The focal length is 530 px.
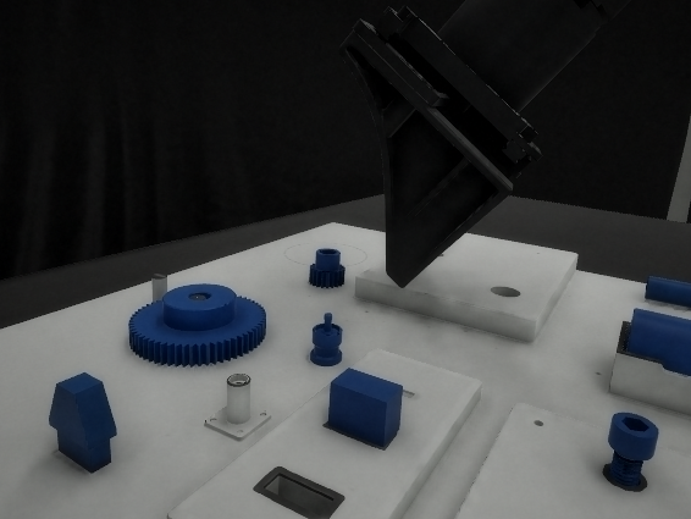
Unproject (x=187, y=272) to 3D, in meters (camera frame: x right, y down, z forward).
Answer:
(-0.101, 0.008, 0.348)

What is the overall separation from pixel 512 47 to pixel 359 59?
68mm

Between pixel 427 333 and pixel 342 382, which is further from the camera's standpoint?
pixel 427 333

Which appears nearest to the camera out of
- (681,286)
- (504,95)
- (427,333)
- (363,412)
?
(363,412)

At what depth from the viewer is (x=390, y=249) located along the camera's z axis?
27.1 centimetres

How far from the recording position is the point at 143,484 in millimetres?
168

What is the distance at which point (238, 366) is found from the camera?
23.7 cm

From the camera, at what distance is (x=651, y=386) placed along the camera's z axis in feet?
0.71

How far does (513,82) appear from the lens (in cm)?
23.5

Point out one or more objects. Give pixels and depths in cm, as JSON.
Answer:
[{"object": "wide blue plug", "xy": [355, 391], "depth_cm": 17.5}, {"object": "large blue gear", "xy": [224, 326], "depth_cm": 25.2}, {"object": "small blue stepped cylinder", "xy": [322, 354], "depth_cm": 24.0}, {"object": "small blue gear", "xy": [326, 263], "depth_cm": 33.2}]

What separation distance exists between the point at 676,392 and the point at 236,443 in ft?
0.57

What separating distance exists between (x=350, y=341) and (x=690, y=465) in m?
0.15

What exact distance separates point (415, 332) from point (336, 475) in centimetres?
12.5

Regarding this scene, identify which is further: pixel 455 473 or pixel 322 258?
pixel 322 258

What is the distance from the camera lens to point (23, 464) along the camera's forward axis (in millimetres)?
175

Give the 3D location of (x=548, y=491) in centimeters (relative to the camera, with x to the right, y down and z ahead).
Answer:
(6.0, 6.8, 15.8)

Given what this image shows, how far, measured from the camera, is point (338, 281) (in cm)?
33.7

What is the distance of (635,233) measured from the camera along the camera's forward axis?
0.55 m
